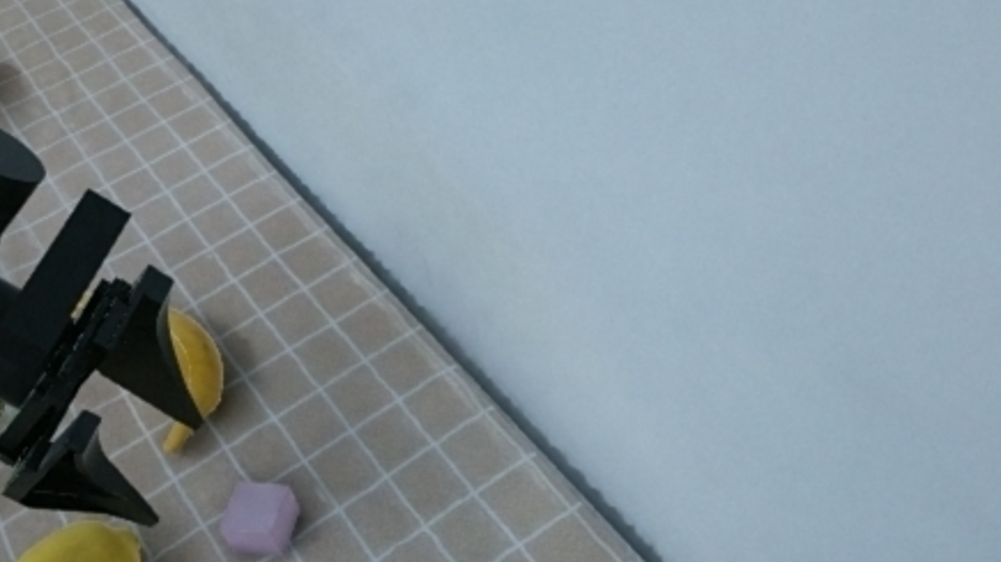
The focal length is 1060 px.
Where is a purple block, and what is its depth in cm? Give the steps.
Location: (254, 530)
Opposite edges: (248, 552), (271, 483)
Size in the image = sqrt((271 - 248)**2 + (552 - 483)**2) = 73 px
True size ~ 4.5 cm
Distance = focal length * true size / size in the image = 1060 * 4.5 / 73 = 65.3 cm
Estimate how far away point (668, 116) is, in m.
0.394
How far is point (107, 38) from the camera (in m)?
1.125
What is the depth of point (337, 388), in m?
0.759
